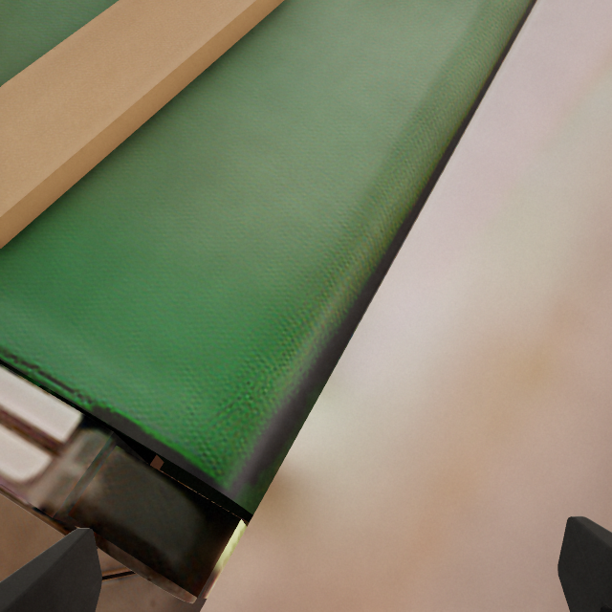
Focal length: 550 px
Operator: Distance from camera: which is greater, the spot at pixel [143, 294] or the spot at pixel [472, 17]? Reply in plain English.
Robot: The spot at pixel [472, 17] is further.
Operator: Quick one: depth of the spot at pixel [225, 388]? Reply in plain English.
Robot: The depth is 28.0 cm.
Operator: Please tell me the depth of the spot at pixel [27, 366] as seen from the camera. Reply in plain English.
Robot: About 28.5 cm.
